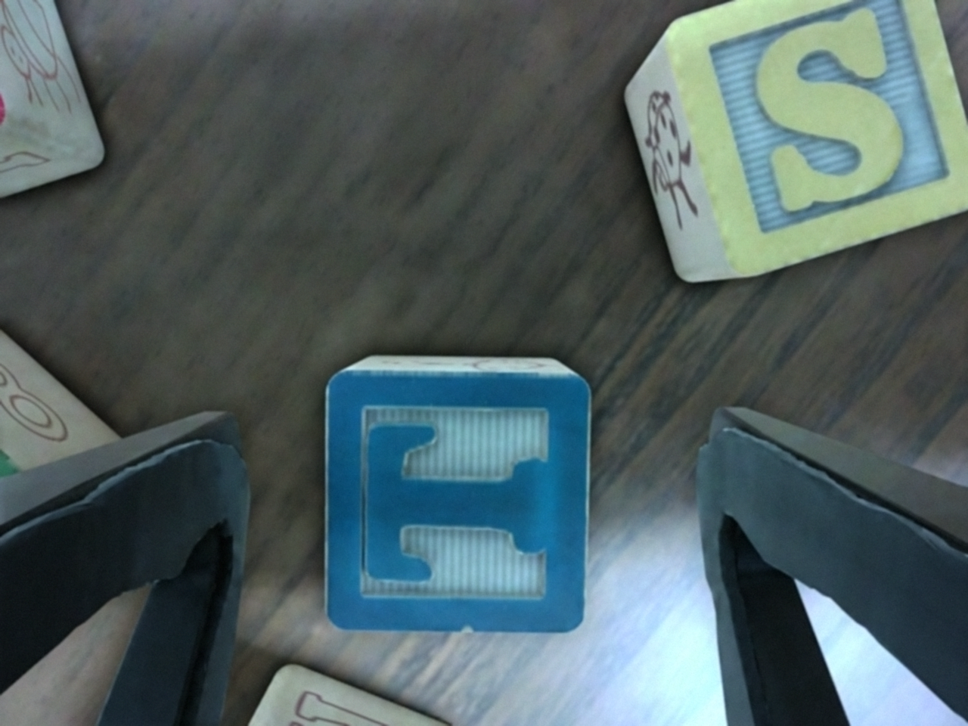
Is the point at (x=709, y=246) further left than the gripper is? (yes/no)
No.
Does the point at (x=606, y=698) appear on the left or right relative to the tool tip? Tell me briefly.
Right.
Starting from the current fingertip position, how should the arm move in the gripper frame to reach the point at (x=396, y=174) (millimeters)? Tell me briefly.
Roughly 11mm left, 19mm up and 46mm forward.
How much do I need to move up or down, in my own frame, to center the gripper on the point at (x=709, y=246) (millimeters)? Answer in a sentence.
You need 18mm up.
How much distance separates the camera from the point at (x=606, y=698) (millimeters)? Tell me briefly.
Maybe 142mm.
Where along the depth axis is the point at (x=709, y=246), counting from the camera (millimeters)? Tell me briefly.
114mm or so.
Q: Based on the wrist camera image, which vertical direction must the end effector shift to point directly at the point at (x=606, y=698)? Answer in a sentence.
Move down in the image.
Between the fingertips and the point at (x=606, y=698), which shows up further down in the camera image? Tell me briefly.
The point at (x=606, y=698) is further down in the camera image.
